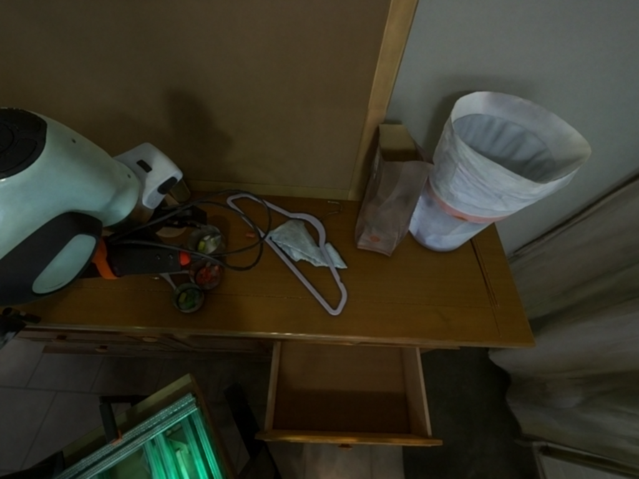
spatial distance the pale blue cloth at (304,242) to the steel measuring cups at (176,297): 13 inches
measured depth of the white bin at (514,135): 23 inches
range to the steel measuring cups at (176,297): 25 inches
lens-to-pale blue cloth at (304,242) distance: 28 inches
the spot at pixel (415,396) camera depth: 36 inches
the brown paper bag at (380,231) camera distance: 26 inches
